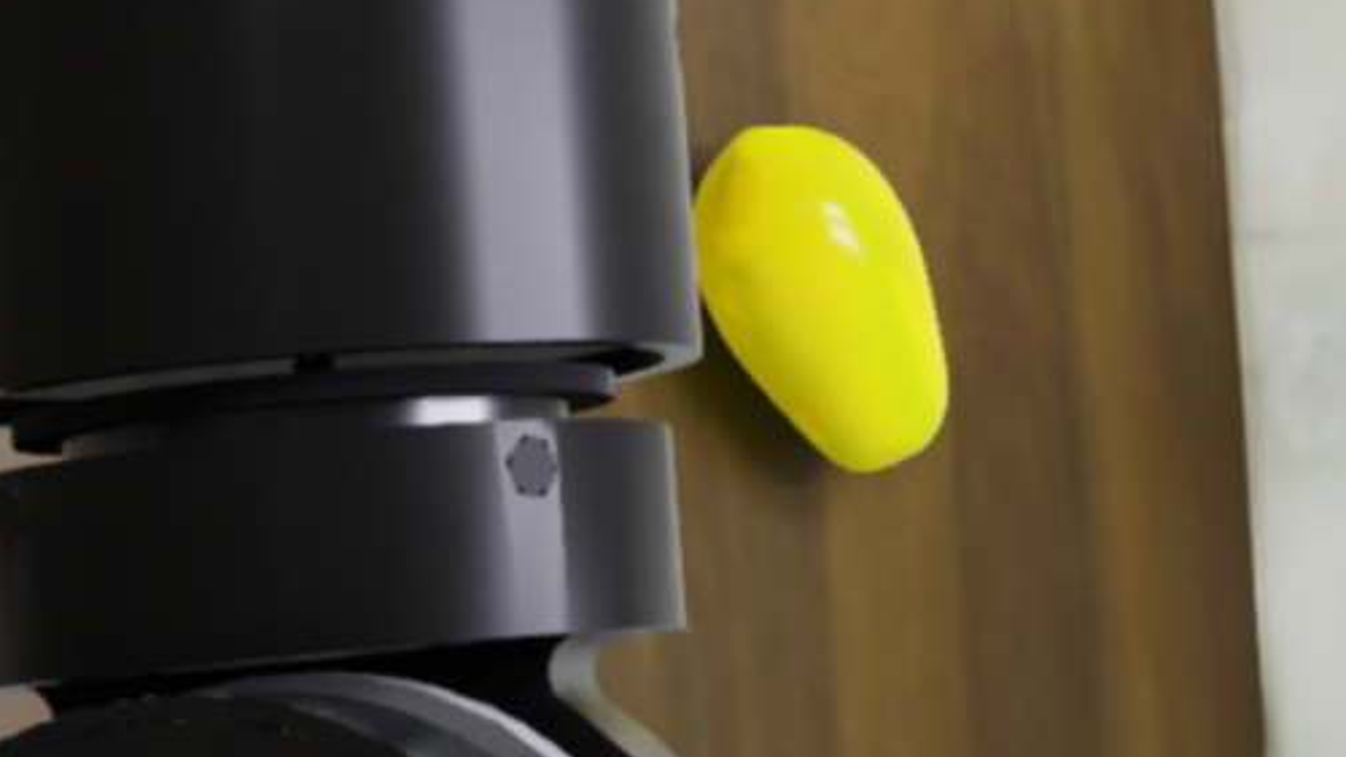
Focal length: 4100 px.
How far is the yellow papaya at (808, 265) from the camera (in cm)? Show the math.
True size ≈ 11.1 cm
Opposite edges: (741, 132), (904, 457)
Size in pixels = √((904 − 741)² + (457 − 132)²) = 364 px
Distance from the camera = focal length × true size ÷ size in pixels = 4100 × 11.1 ÷ 364 = 125.0 cm
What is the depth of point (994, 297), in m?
1.35
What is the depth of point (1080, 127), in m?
1.40
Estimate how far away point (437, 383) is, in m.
0.46
